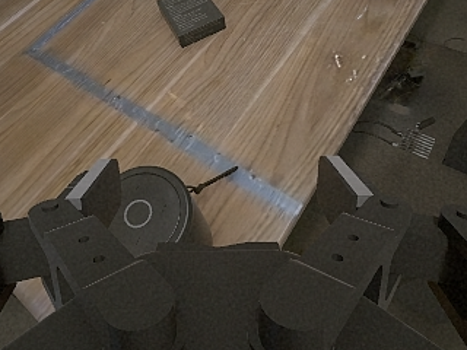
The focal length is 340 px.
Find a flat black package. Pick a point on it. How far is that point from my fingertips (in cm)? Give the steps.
Where the fingertips would meet: at (218, 172), depth: about 15.3 cm
Flat black package: at (207, 19), depth: about 46.8 cm
Ahead = object depth - fingertip depth = 46.8 - 15.3 = 31.5 cm
Right of the fingertips: about -0.8 cm
Down from the fingertips: about -16.7 cm
Distance = sqrt(ahead^2 + right^2 + down^2) = sqrt(31.5^2 + (-0.8)^2 + (-16.7)^2) = 35.7 cm
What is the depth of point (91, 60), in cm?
49.7
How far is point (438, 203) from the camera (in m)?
1.142
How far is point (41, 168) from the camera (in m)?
0.409
